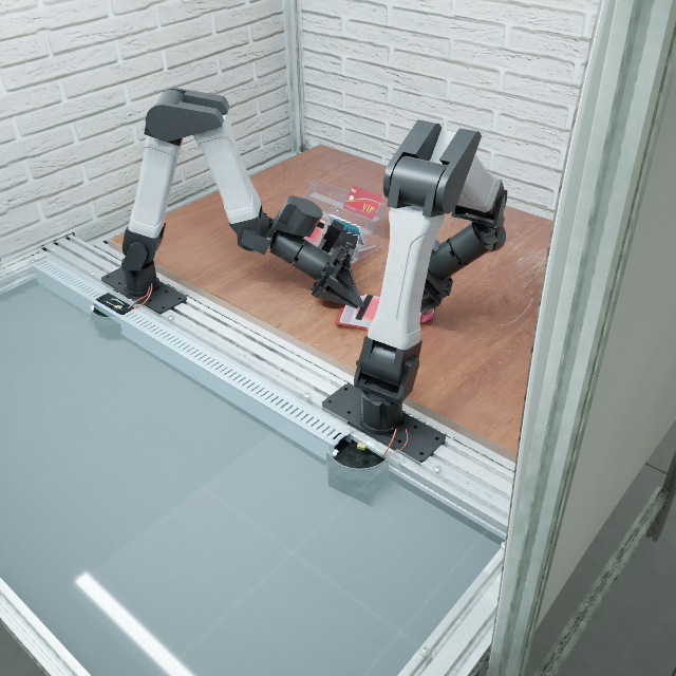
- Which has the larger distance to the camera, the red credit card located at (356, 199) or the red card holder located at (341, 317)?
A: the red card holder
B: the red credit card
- B
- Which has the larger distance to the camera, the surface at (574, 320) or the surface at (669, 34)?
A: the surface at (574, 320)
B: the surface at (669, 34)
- A
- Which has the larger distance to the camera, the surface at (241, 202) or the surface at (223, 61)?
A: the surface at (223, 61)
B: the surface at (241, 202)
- A
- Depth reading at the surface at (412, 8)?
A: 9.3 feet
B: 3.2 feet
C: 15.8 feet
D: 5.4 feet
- D
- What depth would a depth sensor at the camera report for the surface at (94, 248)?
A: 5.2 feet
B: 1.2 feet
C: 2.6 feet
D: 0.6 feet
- A
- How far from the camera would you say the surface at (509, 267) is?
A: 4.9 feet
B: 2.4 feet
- A
